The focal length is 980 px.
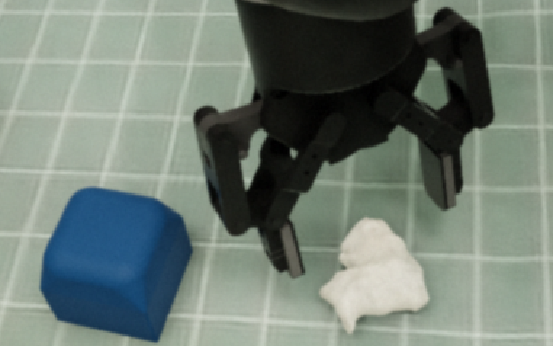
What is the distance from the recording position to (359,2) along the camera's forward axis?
245 mm

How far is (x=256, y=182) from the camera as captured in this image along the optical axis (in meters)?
0.47

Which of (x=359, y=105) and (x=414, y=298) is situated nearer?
(x=359, y=105)

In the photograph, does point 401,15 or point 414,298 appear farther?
point 414,298

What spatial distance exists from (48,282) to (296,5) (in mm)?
320

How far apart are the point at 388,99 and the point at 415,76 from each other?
21 mm

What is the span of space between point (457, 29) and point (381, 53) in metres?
0.07

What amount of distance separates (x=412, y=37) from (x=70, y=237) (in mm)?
219

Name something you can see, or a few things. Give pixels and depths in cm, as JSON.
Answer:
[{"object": "crumpled tissue", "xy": [372, 250], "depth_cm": 54.5}, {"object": "blue block", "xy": [115, 266], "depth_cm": 51.0}]

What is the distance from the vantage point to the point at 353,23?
0.39 m

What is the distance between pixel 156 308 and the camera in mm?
535

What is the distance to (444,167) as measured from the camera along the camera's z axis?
49.2 cm

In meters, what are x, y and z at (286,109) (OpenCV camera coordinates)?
(0.004, -0.028, 0.433)

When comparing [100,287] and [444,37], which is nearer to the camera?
[444,37]

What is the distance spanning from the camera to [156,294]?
1.742 feet

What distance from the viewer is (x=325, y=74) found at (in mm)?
403

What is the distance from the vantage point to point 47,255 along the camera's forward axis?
52.1 cm

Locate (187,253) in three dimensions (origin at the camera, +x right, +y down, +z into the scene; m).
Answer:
(-0.052, 0.047, 0.574)
